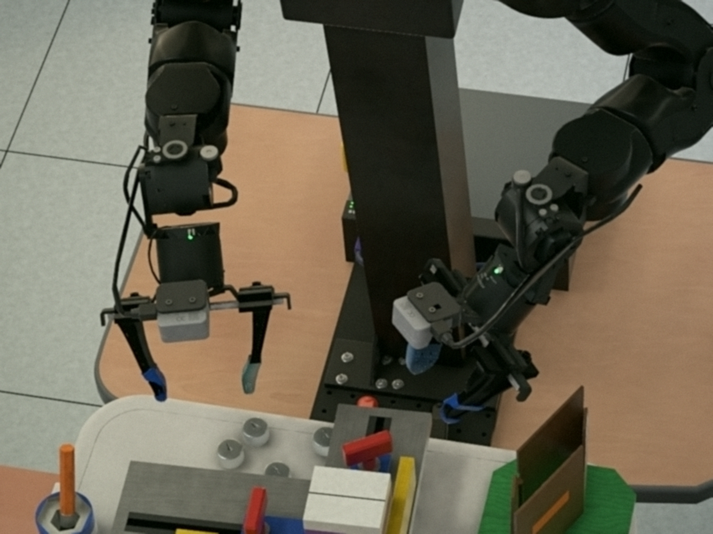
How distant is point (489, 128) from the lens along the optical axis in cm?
273.5

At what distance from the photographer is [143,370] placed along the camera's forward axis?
219.7cm

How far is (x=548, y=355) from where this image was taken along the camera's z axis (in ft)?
8.619

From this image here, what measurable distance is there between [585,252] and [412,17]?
0.692m

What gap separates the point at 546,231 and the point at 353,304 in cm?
62.9

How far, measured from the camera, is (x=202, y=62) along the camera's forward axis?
2.230m

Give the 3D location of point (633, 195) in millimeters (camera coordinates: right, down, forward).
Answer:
(238, -61, 2141)

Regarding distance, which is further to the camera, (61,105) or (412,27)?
(61,105)

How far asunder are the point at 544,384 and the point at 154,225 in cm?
58.7

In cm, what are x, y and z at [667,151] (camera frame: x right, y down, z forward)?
(26.7, -10.0, 214.6)

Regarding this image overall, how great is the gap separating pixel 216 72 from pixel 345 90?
4.55 inches

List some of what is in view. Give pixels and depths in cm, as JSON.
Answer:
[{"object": "box", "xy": [555, 490], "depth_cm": 216.9}, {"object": "orange rod", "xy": [66, 478], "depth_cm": 222.2}]

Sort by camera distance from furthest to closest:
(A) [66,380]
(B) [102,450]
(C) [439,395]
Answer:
(A) [66,380] → (C) [439,395] → (B) [102,450]

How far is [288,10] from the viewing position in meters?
2.107

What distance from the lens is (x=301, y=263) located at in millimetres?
2727

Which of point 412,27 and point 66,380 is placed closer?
point 412,27

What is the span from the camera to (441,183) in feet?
7.576

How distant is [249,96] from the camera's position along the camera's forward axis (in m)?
3.923
